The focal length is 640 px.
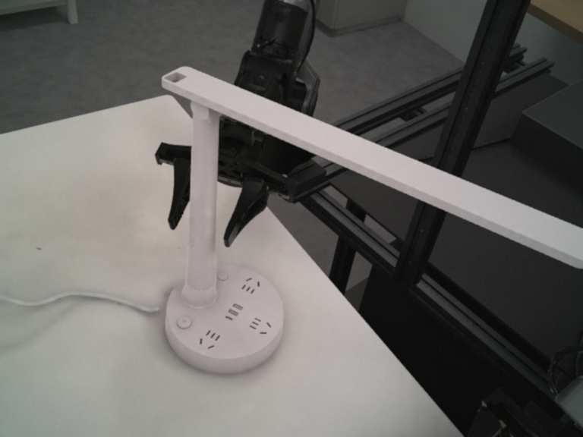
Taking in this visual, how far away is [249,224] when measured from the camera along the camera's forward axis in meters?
0.92

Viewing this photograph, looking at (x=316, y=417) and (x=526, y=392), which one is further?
(x=526, y=392)

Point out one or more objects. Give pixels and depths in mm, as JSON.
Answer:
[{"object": "white desk lamp", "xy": [208, 302], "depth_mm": 761}, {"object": "white power cord", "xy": [29, 303], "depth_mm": 731}]

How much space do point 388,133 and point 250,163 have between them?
1.637ft

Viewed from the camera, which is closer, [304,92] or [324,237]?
[304,92]

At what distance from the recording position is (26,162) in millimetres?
955

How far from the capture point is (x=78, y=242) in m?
0.85

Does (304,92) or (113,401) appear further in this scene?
(304,92)

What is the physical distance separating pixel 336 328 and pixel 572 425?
0.34 meters

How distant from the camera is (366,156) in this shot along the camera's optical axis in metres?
0.51

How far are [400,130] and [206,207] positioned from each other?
596 millimetres

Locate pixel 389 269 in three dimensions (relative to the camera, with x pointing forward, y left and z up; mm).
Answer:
(967, -148, -78)

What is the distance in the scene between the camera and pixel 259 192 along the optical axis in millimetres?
686

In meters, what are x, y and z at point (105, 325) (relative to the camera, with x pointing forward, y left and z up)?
(0.763, 0.222, -0.129)

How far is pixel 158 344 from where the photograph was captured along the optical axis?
2.473 feet

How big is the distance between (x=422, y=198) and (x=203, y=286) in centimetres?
34.0

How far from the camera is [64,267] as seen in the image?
820 mm

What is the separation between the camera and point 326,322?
31.75 inches
